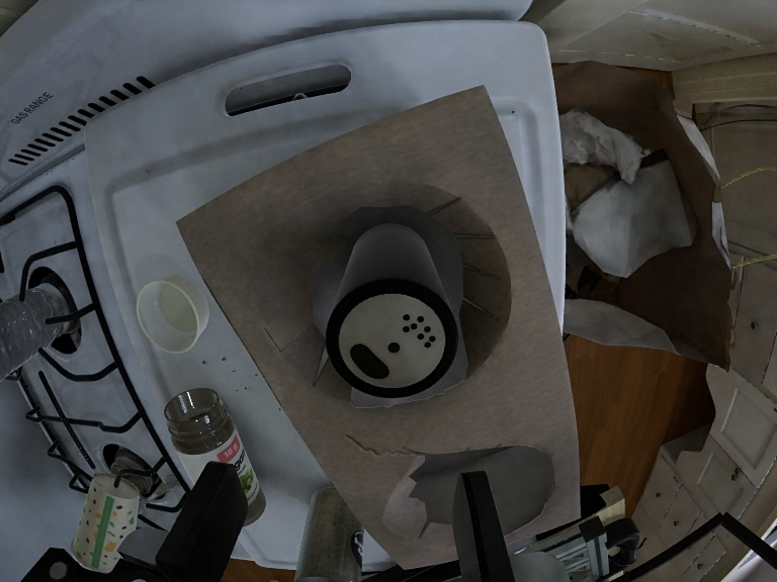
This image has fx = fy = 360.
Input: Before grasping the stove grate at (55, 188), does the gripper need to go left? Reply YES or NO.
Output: YES
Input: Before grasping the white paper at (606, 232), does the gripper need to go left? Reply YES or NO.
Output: NO
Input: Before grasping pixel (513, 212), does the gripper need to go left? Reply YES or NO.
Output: NO
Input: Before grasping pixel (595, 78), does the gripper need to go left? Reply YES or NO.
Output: NO
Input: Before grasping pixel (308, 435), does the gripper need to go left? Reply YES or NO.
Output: YES
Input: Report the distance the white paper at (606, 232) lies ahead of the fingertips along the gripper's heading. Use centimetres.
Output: approx. 26.8cm
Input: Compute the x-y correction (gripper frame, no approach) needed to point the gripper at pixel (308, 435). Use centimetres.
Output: 1.9cm to the left / 1.5cm down
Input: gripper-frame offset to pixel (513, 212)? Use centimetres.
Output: 4.9cm to the right / 7.0cm up / 3.3cm forward
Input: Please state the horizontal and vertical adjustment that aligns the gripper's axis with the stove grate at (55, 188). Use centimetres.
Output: 27.3cm to the left / 10.0cm up
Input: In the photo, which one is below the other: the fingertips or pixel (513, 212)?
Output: the fingertips
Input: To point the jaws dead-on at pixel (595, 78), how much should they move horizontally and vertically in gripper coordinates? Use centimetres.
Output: 23.0cm to the right / 20.4cm up
